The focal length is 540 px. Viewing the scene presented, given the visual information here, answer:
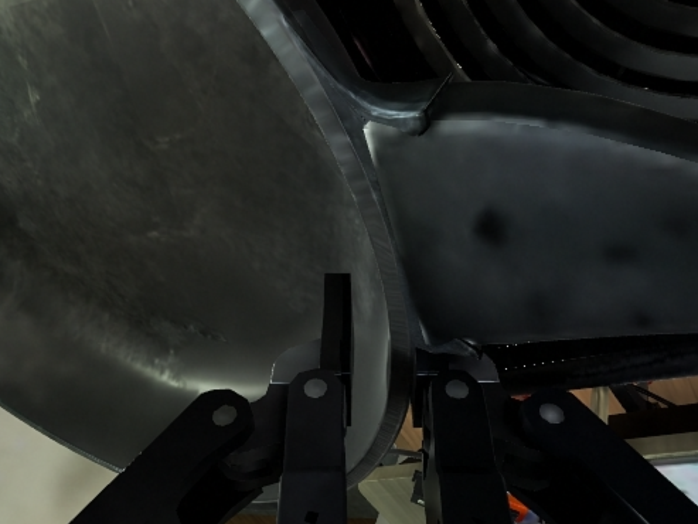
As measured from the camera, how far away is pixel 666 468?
1.346 feet

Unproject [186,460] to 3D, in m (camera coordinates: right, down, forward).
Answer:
(-0.031, 0.038, 0.103)

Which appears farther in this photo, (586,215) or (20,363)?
(20,363)

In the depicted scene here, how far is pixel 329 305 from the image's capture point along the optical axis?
0.14 meters

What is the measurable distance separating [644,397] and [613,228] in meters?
0.50

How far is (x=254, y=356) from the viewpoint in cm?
25.4

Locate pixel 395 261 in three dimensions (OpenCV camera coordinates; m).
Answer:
(0.010, 0.000, 0.115)

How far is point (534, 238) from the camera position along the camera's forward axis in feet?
0.32

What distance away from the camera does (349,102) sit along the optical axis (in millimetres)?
98

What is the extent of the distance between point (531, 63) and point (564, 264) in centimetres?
12.5

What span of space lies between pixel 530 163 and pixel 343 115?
0.112ft

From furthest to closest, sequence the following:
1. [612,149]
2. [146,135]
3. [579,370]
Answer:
[579,370]
[146,135]
[612,149]

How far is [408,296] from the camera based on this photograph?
120 mm

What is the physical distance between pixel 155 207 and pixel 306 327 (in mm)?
79

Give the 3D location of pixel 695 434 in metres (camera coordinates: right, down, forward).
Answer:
(0.265, 0.132, 0.410)

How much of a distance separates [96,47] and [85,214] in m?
0.08

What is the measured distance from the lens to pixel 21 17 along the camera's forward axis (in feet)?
0.62

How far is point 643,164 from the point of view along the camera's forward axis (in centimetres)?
8.0

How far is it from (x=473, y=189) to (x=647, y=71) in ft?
0.30

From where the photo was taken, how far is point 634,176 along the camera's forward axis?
8.1 cm

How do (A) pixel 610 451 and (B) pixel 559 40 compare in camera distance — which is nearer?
(A) pixel 610 451

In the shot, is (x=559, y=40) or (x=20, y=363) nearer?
(x=559, y=40)

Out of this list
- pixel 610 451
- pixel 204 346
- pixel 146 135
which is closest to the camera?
pixel 610 451
